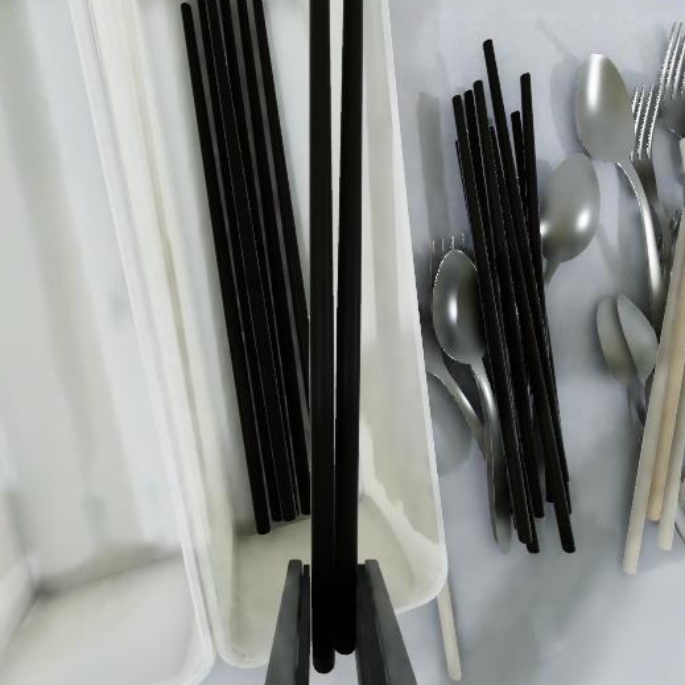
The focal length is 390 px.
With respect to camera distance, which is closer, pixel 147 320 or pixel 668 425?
pixel 147 320

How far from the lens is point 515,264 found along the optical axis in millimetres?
210

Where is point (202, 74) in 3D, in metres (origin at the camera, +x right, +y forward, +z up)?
(-0.062, 0.168, 0.118)

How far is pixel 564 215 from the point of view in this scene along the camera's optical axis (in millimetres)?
217

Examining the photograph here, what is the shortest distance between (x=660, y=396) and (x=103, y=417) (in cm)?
31.9

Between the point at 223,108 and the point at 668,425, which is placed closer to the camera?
the point at 223,108

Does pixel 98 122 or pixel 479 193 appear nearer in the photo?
pixel 98 122

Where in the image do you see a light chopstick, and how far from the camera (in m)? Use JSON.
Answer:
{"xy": [668, 508], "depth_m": 0.265}

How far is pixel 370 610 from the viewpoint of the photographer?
0.102 meters

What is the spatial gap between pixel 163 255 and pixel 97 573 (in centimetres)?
15.1

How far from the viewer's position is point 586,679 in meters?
0.282

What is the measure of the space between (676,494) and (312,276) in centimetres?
29.5

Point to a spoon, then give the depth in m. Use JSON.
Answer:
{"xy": [454, 306], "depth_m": 0.214}

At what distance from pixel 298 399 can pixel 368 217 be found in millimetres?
90

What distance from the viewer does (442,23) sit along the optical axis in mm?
205

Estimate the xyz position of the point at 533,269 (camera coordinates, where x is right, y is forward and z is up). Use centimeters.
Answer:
(10.2, 21.7, 3.9)

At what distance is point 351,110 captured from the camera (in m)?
0.105

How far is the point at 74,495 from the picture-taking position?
0.538 feet

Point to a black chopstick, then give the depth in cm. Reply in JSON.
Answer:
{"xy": [247, 434], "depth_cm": 18.0}

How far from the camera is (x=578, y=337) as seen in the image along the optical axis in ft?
0.829
